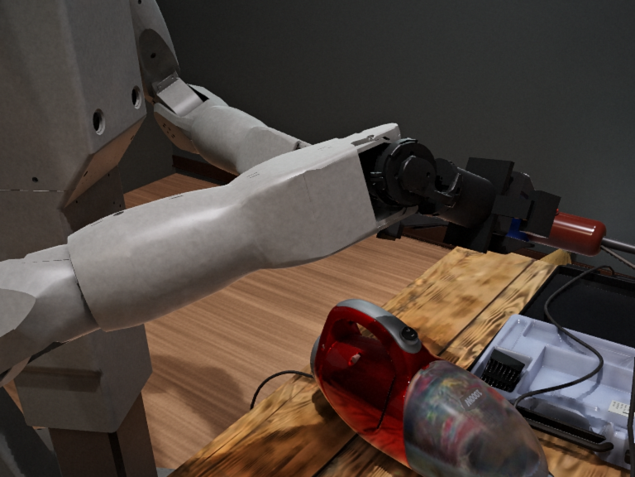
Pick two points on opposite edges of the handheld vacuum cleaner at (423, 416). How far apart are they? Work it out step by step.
Actual size ≈ 14.2 cm
Edges: (393, 458), (461, 366)
Apparent size = √((461 − 393)² + (458 − 366)²) = 114 px
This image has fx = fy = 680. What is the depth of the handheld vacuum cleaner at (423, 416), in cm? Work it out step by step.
Distance = focal length × actual size / apparent size = 680 × 14.2 / 114 = 84.7 cm
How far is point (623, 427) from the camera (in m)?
0.91
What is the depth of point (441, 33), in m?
2.63
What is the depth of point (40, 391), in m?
1.05
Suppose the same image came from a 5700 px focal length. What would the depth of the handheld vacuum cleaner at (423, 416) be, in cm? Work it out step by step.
Distance = focal length × actual size / apparent size = 5700 × 14.2 / 114 = 710.0 cm
